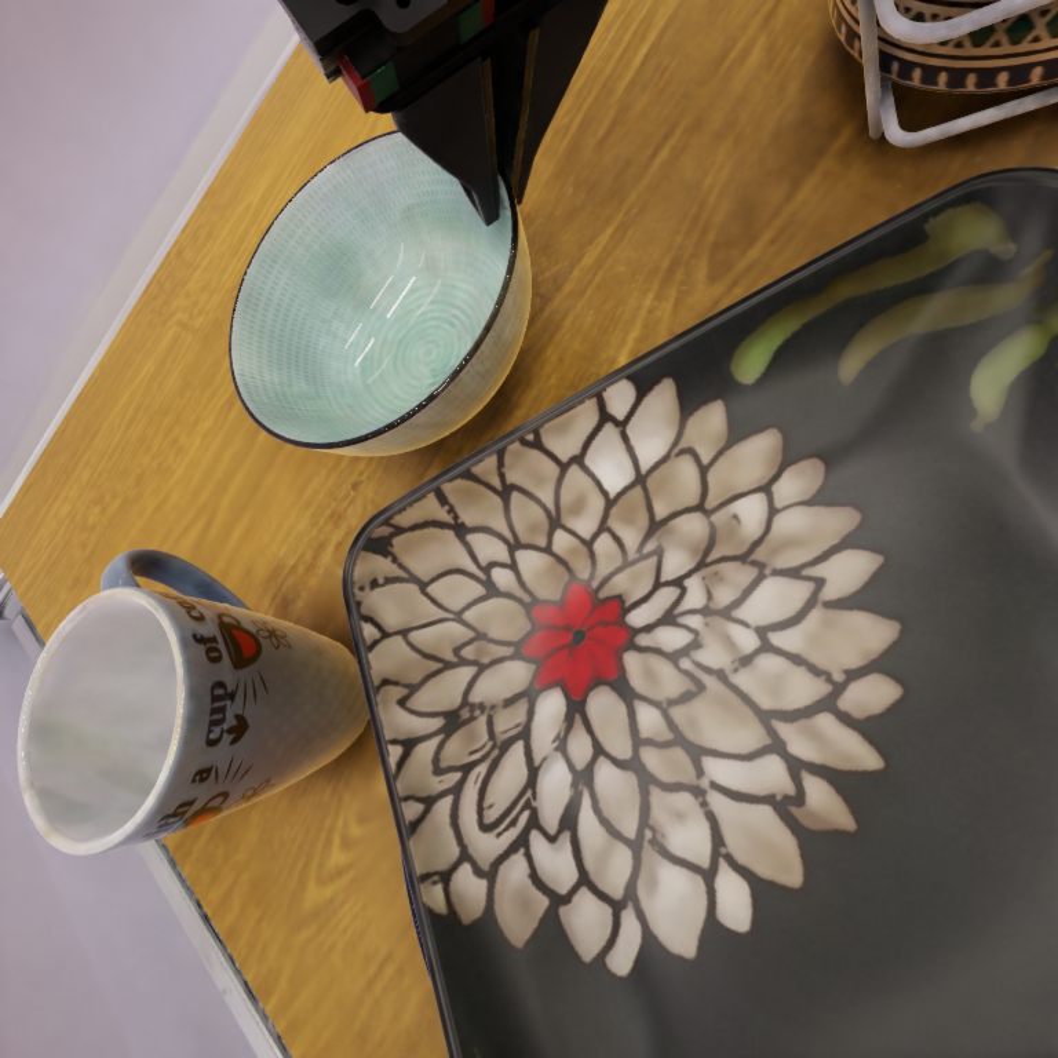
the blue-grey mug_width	8.0cm
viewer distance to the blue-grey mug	21.2cm
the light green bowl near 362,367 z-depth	24.0cm
